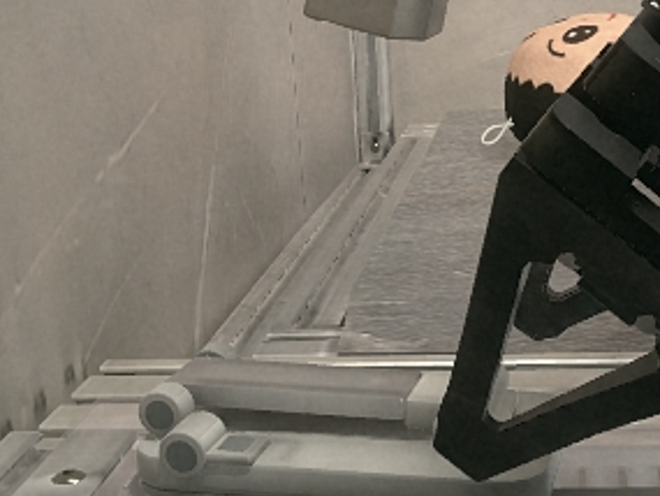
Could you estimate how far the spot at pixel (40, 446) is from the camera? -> 40.7 centimeters
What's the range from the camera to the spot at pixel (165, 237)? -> 60.7 centimeters
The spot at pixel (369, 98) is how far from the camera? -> 118.6 centimeters
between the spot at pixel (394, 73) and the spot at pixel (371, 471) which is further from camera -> the spot at pixel (394, 73)
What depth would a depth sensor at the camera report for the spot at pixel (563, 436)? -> 29.0 centimeters
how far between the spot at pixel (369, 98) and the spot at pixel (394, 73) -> 3.6 centimeters
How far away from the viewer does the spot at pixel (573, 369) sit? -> 44.4 centimeters
